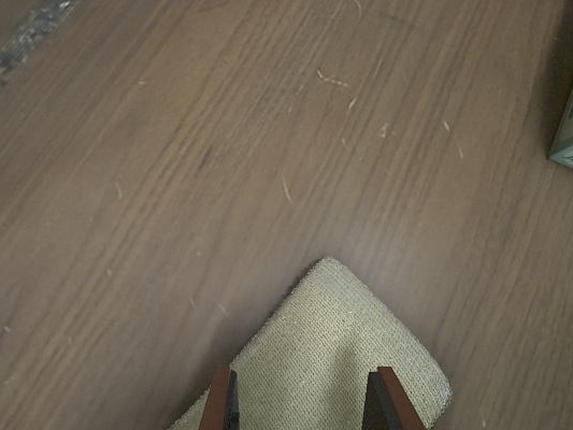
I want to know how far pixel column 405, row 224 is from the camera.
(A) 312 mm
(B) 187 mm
B
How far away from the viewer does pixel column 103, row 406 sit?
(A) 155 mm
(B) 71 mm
A
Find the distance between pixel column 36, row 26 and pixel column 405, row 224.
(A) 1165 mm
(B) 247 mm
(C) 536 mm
B
